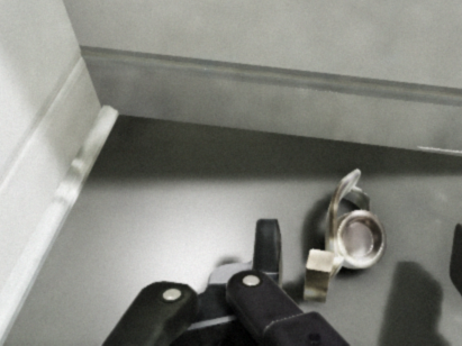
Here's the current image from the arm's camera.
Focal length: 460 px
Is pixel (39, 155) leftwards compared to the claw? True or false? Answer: True.
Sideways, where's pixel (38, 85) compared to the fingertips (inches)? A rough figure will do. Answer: Around 4 inches to the left.
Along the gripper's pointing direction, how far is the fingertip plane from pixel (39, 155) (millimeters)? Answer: Around 14 millimeters forward.
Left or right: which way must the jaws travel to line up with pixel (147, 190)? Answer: I'd say left.
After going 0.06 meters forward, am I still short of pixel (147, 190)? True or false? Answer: False.
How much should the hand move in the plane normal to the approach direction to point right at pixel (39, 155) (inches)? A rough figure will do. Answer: Go 5 inches to the left and 1 inch up.
